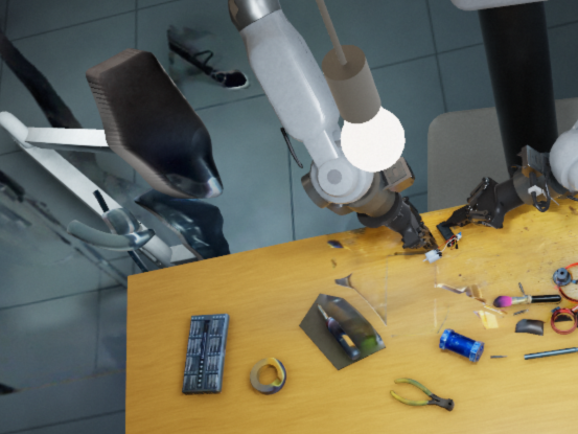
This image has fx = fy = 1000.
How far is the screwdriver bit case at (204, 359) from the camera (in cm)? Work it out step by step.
True size ≈ 15.0 cm
Edge pixels: (201, 394), (210, 314)
Apparent size = sqrt((210 - 201)^2 + (394 - 314)^2) = 81 px
Depth = focal length * true size / apparent size = 1000 * 15.0 / 81 = 185.2 cm
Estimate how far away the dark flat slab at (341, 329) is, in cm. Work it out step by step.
True size ≈ 9.4 cm
Edge pixels: (319, 349), (360, 313)
Apparent size = sqrt((360 - 319)^2 + (349 - 313)^2) = 55 px
Depth = focal length * true size / apparent size = 1000 * 9.4 / 55 = 170.9 cm
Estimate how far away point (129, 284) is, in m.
1.894
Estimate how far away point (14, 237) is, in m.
3.142
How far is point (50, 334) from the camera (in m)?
2.950
